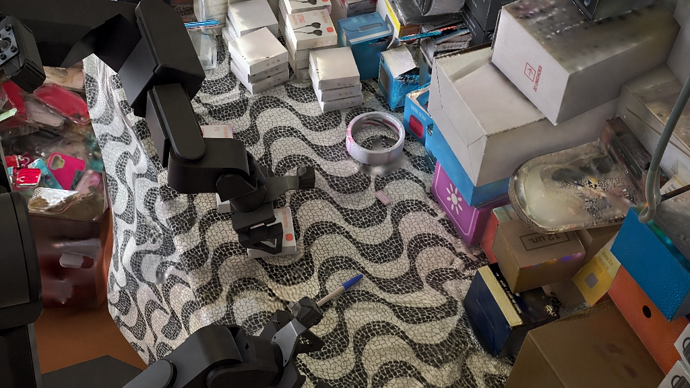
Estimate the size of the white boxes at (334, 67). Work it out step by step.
Real size ~ 7.6 cm
Edge pixels: (312, 70), (356, 65)
Size in the image = sqrt((356 - 312)**2 + (70 - 65)**2) = 44 px
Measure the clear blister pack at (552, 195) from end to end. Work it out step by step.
Real size ~ 17.0 cm
Edge pixels: (512, 206), (626, 177)
Size in the image = sqrt((626 - 512)**2 + (206 - 177)**2) = 118 px
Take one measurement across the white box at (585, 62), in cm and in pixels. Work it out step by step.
Real size ~ 24.1 cm
Edge pixels: (493, 62), (666, 62)
Size in the image = 666 - 493 = 173 px
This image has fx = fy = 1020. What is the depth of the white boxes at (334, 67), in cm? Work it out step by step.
Depth = focal length * real size / size in the image = 1020 * 7.6 / 44 = 176.2 cm
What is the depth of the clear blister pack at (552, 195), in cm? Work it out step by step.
Depth = focal length * real size / size in the image = 1020 * 17.0 / 118 = 146.9 cm
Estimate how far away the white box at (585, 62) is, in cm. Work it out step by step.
Depth = focal length * real size / size in the image = 1020 * 24.1 / 173 = 142.1 cm
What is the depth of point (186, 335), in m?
2.097
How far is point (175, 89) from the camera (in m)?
1.493
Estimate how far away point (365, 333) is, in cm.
150.8
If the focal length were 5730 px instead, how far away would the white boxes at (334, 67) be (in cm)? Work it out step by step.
Depth = focal length * real size / size in the image = 5730 * 7.6 / 44 = 989.7 cm
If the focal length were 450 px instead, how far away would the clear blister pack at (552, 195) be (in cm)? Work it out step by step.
Depth = focal length * real size / size in the image = 450 * 17.0 / 118 = 64.8 cm
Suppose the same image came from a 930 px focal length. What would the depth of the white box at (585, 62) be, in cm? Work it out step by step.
Depth = focal length * real size / size in the image = 930 * 24.1 / 173 = 129.6 cm
